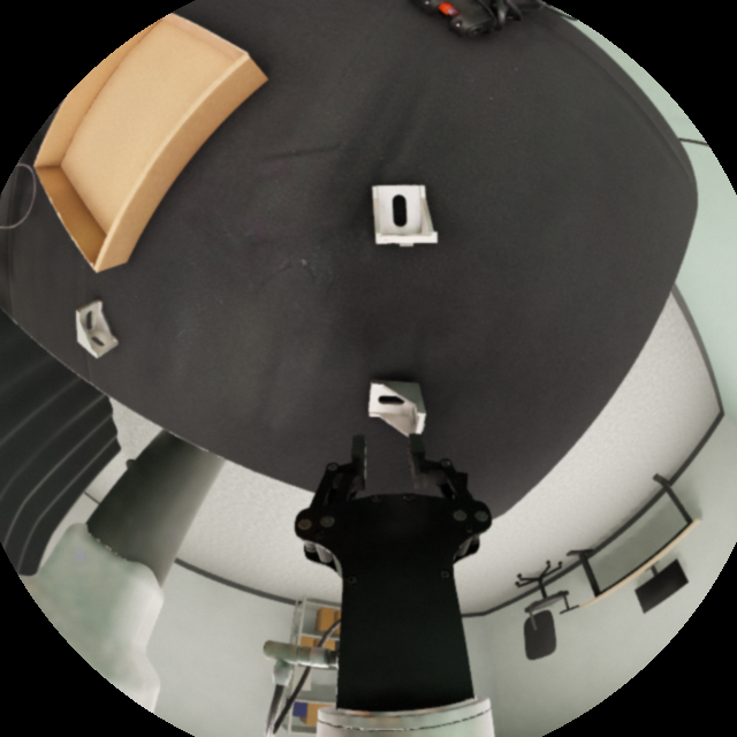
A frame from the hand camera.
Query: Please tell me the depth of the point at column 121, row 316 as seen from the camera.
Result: 0.204m
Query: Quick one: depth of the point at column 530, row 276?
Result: 0.187m
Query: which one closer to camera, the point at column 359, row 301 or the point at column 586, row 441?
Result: The point at column 359, row 301
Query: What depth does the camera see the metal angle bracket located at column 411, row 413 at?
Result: 0.228m
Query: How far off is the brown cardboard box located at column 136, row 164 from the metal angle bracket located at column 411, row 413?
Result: 0.333m
